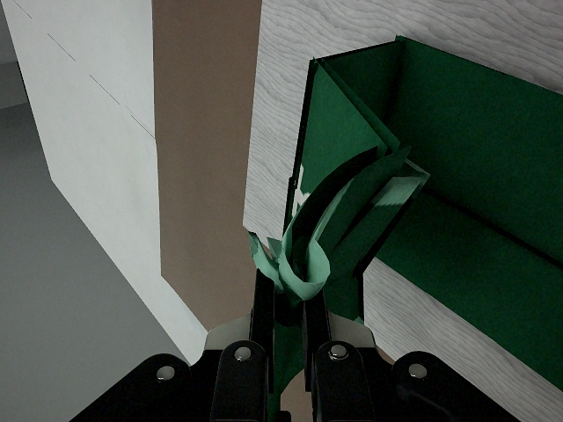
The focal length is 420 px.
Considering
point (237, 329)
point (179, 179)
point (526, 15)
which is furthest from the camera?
point (179, 179)

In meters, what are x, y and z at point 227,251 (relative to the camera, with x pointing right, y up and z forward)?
(-0.100, -0.075, 0.775)

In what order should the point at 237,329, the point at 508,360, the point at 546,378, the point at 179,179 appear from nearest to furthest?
1. the point at 237,329
2. the point at 546,378
3. the point at 508,360
4. the point at 179,179

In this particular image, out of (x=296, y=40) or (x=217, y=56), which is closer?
(x=296, y=40)

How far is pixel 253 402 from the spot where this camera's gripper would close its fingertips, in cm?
6.0

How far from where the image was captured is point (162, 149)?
2.577ft

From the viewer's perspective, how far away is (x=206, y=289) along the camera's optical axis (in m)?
0.933

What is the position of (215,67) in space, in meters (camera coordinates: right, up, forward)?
(-0.089, 0.193, 0.565)

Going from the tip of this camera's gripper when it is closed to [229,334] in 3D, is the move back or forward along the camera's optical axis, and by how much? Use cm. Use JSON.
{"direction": "back", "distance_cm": 3.2}

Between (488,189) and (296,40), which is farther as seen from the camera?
(296,40)

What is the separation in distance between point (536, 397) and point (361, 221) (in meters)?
0.228

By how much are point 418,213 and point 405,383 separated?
0.211 meters

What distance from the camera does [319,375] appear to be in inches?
3.99

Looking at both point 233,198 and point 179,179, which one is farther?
point 179,179

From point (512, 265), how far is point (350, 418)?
0.211 m

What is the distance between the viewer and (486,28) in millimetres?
222

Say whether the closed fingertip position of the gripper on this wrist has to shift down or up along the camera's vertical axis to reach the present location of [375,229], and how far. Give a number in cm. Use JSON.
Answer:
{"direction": "up", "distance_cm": 1.9}

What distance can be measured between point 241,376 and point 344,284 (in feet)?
0.447

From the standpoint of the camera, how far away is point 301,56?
1.063 ft

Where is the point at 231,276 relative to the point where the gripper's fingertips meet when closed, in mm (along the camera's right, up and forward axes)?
(-98, -98, 655)

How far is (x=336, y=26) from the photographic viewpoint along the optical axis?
11.39 inches

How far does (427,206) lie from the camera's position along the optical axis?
28.5cm

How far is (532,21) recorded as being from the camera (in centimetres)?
20.6

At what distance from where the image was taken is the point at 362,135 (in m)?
0.183

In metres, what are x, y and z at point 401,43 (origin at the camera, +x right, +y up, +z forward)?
(0.071, 0.099, 0.248)

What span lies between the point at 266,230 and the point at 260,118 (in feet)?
0.436

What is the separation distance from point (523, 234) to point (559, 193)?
0.108 feet
